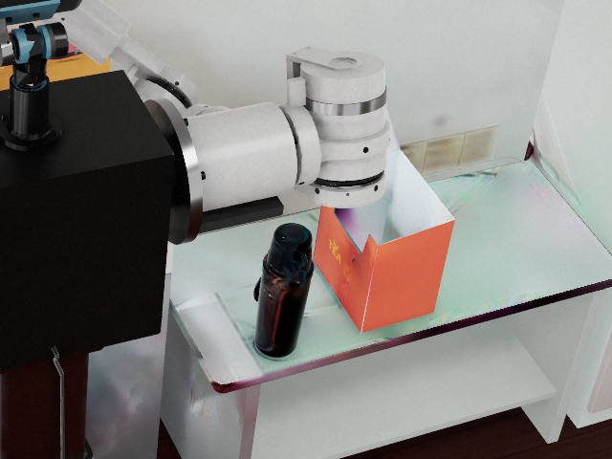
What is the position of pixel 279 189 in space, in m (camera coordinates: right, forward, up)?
(-0.032, 2.006, 0.048)

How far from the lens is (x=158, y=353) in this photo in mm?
2914

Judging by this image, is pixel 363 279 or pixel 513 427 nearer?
pixel 363 279

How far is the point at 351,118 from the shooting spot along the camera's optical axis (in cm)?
200.6

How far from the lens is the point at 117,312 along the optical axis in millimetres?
1976

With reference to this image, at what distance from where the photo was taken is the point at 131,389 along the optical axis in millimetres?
2946

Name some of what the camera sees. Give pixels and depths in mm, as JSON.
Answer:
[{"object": "dark water bottle", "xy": [273, 316], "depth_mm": 2723}]

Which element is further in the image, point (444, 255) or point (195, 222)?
point (444, 255)

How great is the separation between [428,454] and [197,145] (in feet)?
4.88

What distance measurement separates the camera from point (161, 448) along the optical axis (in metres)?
3.21

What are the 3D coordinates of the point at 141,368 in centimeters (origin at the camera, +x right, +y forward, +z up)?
(-28.9, 292.1, -24.4)

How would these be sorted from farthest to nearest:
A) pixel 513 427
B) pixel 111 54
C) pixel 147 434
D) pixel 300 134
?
pixel 513 427
pixel 147 434
pixel 111 54
pixel 300 134

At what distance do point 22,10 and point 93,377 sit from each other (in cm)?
122.4

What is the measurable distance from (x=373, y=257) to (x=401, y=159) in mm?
235

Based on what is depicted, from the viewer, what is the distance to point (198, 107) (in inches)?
88.01

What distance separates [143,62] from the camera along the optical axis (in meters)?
2.29

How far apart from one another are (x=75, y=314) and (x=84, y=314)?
12 mm

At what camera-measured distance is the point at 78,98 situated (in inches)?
75.09
